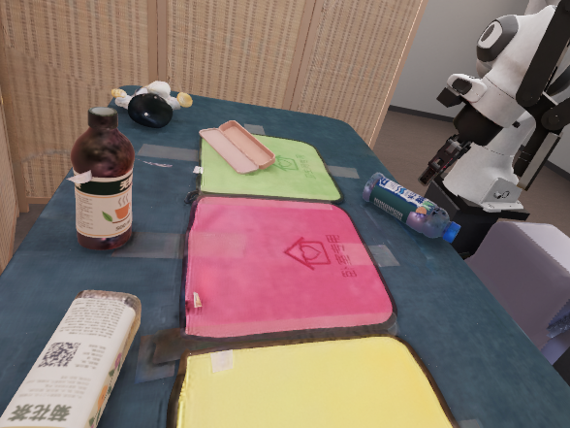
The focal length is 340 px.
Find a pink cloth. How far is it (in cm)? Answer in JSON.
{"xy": [235, 252], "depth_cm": 51.2}
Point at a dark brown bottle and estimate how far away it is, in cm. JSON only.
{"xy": [110, 178], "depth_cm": 40.8}
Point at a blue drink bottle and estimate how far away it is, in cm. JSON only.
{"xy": [429, 224], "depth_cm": 67.0}
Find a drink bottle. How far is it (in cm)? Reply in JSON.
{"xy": [54, 412], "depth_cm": 25.0}
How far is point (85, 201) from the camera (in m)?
0.41
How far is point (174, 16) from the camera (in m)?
1.24
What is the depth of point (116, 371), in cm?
31.5
